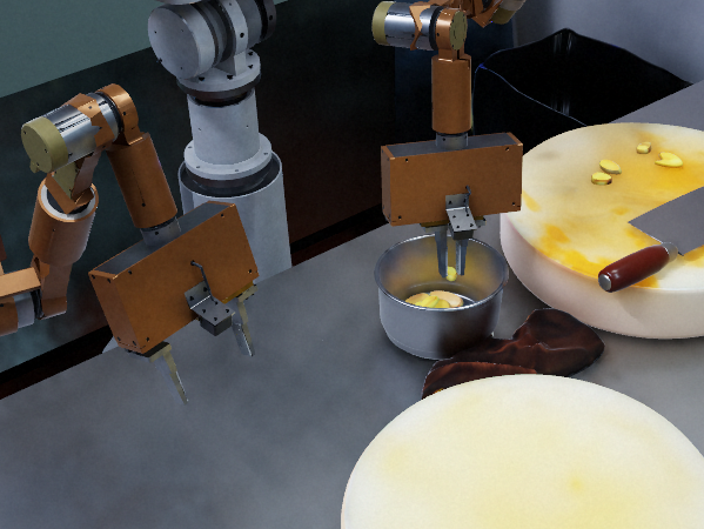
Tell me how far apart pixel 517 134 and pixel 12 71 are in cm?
107.5

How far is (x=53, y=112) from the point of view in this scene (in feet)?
3.440

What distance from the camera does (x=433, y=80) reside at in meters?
1.310

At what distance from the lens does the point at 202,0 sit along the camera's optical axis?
1591mm

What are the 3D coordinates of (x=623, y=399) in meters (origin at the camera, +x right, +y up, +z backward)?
(0.285, -0.141, -1.247)

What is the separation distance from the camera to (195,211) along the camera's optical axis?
1.187 meters

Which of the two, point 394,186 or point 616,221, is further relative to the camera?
point 616,221

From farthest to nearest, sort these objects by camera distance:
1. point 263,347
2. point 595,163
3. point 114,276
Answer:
point 595,163 → point 263,347 → point 114,276

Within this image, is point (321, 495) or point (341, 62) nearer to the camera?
point (321, 495)

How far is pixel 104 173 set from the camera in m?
2.188

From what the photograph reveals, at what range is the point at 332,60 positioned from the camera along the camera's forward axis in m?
2.381

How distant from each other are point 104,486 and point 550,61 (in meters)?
1.797

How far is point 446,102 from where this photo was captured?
1306 mm

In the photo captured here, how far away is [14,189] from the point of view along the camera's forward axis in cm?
209.3

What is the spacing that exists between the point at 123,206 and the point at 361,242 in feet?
2.627

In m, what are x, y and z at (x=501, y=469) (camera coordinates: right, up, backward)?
(0.148, -0.203, -1.174)

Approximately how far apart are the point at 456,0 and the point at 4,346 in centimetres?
127.6

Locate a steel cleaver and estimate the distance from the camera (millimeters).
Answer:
[692,211], 1476 millimeters
